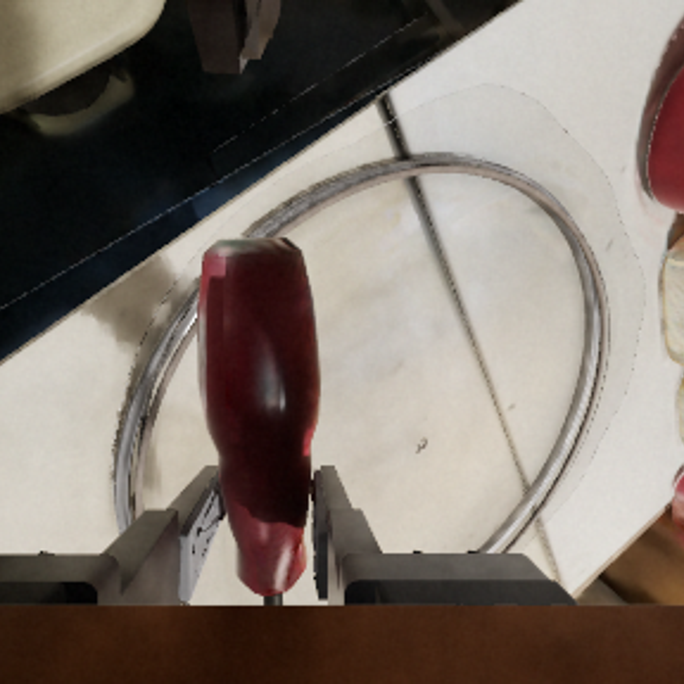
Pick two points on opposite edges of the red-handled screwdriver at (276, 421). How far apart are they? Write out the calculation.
Actual span ≈ 2.7 cm
Edges: (204, 421), (317, 421)
Span in pixels = 317 − 204 = 113 px
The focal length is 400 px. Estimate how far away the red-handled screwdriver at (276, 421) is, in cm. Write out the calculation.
Depth = focal length × actual span / span in pixels = 400 × 2.7 / 113 = 9.6 cm
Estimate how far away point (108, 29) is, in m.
0.426
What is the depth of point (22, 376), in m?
0.189
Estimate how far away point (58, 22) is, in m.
0.411
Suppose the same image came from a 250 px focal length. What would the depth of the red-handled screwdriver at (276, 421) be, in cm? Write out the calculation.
Depth = focal length × actual span / span in pixels = 250 × 2.7 / 113 = 6.0 cm
